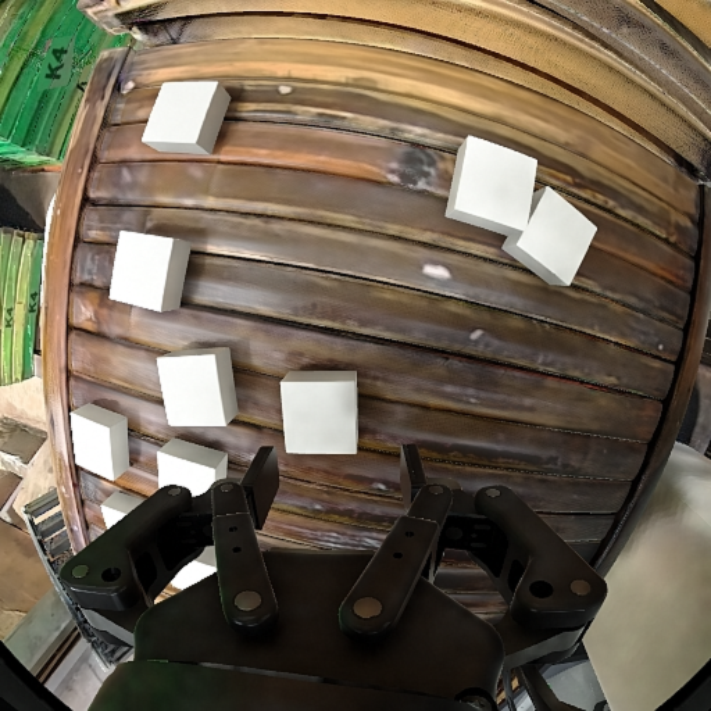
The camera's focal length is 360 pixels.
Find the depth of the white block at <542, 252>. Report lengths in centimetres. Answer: Around 18.7cm.
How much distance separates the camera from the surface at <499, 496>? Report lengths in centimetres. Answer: Around 10.2cm.
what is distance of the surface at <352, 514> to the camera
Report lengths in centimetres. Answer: Around 25.4cm.
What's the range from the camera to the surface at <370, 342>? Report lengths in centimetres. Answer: Around 23.0cm.
